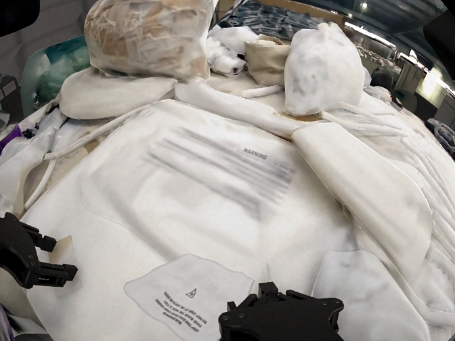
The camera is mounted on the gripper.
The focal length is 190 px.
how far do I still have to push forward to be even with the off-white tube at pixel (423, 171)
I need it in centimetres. approx. 6.8cm
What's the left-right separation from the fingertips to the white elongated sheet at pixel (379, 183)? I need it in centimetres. right 18.0cm
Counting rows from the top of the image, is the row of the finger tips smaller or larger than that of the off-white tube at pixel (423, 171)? larger
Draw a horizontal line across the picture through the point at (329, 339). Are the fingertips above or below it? above
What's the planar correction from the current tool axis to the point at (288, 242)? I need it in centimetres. right 3.6cm; up 3.9cm
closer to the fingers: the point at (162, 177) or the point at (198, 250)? the point at (198, 250)
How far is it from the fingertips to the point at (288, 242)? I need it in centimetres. approx. 6.5cm
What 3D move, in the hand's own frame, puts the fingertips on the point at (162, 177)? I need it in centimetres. left 12.6cm; up 12.2cm; forward 8.5cm
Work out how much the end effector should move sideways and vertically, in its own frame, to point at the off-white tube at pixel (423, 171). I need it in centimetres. right 38.8cm; up 13.8cm
